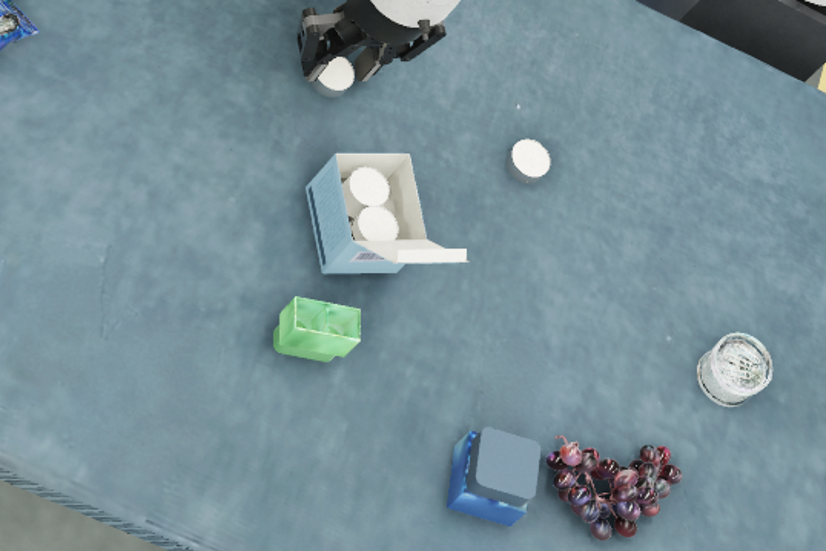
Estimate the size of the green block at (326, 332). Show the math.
Real size ≈ 7.0 cm
Endpoints: (279, 323), (358, 338)
Size in the image = √((358 − 279)² + (338 − 323)²) = 80 px
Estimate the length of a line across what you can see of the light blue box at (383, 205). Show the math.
Real size ≈ 10.9 cm
Endpoints: (375, 153), (394, 273)
Size in the image = √((394 − 375)² + (273 − 153)²) = 121 px
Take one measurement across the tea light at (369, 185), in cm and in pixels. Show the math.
Real size ≈ 4.1 cm
Endpoints: (350, 205), (382, 174)
Size in the image = √((382 − 350)² + (205 − 174)²) = 45 px
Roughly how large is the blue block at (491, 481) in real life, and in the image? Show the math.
Real size ≈ 8.1 cm
Endpoints: (481, 518), (506, 431)
Size in the image = √((506 − 481)² + (518 − 431)²) = 91 px
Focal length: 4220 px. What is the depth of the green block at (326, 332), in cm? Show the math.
Depth = focal length × real size ÷ size in the image = 4220 × 7.0 ÷ 80 = 369.2 cm
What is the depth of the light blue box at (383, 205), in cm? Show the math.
Depth = focal length × real size ÷ size in the image = 4220 × 10.9 ÷ 121 = 380.1 cm
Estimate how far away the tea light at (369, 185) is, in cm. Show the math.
Depth = focal length × real size ÷ size in the image = 4220 × 4.1 ÷ 45 = 384.5 cm
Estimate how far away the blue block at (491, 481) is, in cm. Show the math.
Depth = focal length × real size ÷ size in the image = 4220 × 8.1 ÷ 91 = 375.6 cm
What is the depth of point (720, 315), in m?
3.882
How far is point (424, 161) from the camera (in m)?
3.819
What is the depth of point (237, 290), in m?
3.687
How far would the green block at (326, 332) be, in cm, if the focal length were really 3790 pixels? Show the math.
Depth = focal length × real size ÷ size in the image = 3790 × 7.0 ÷ 80 = 331.6 cm
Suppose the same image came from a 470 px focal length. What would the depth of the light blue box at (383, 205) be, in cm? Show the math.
Depth = focal length × real size ÷ size in the image = 470 × 10.9 ÷ 121 = 42.3 cm
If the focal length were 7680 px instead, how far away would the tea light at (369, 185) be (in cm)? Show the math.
Depth = focal length × real size ÷ size in the image = 7680 × 4.1 ÷ 45 = 699.7 cm
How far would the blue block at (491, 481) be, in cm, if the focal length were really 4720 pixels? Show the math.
Depth = focal length × real size ÷ size in the image = 4720 × 8.1 ÷ 91 = 420.1 cm
